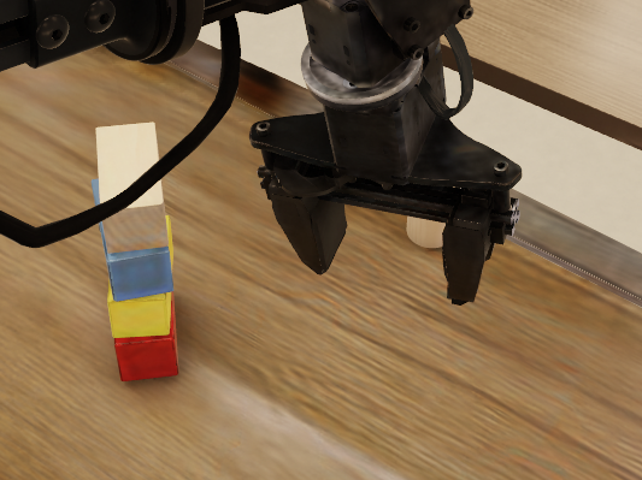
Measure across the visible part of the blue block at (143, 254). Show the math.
Real size ≈ 3.1 cm
Edge pixels: (106, 262), (169, 250)
Apparent size = sqrt((169 - 106)^2 + (262 - 250)^2) = 64 px
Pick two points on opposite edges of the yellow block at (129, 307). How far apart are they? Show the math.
Real size ≈ 3.1 cm
Edge pixels: (108, 307), (170, 307)
Apparent size = 170 - 108 = 62 px
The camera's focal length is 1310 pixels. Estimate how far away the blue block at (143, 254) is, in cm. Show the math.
Distance from the camera = focal length * real size / apparent size = 1310 * 3.1 / 64 = 63.5 cm
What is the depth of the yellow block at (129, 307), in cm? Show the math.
Distance from the camera = focal length * real size / apparent size = 1310 * 3.1 / 62 = 65.5 cm
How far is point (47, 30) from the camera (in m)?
0.31
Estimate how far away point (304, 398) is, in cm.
68.7
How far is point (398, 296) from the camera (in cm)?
73.9
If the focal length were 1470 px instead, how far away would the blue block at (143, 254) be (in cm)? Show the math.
Distance from the camera = focal length * real size / apparent size = 1470 * 3.1 / 64 = 71.2 cm
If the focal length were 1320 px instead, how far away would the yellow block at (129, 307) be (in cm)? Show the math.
Distance from the camera = focal length * real size / apparent size = 1320 * 3.1 / 62 = 66.0 cm
